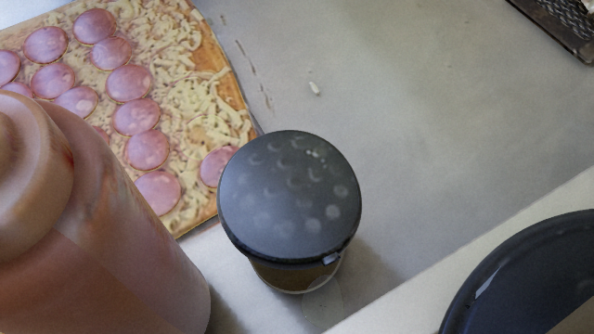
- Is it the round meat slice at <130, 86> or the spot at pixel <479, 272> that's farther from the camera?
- The round meat slice at <130, 86>, it's more distant.
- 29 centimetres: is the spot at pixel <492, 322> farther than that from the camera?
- no
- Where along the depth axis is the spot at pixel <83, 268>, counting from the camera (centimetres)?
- The spot at pixel <83, 268> sits about 16.3 centimetres away.
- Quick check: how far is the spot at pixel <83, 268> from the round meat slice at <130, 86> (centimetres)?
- The distance is about 27.6 centimetres.
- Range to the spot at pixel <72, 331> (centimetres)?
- It's roughly 19.3 centimetres from the lens.
